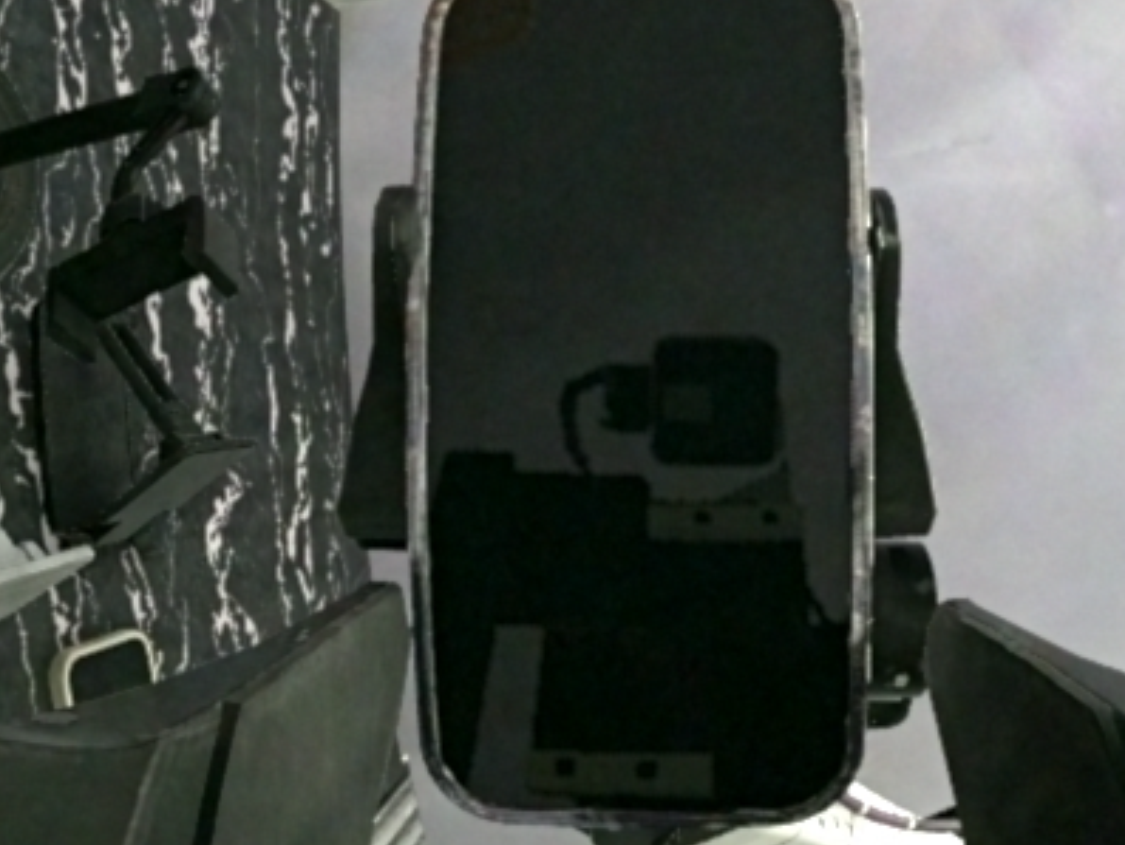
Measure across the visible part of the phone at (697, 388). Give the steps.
Real size: about 7.6 cm
Edges: (405, 388), (872, 388)
Apparent size = 872 - 405 = 467 px
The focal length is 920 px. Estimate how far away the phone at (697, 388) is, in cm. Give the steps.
Distance from the camera = focal length * real size / apparent size = 920 * 7.6 / 467 = 15.0 cm
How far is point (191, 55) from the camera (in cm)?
51.8
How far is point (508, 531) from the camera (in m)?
0.145
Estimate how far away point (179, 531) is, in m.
0.479
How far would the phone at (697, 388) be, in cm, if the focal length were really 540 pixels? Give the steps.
Distance from the camera = focal length * real size / apparent size = 540 * 7.6 / 467 = 8.8 cm
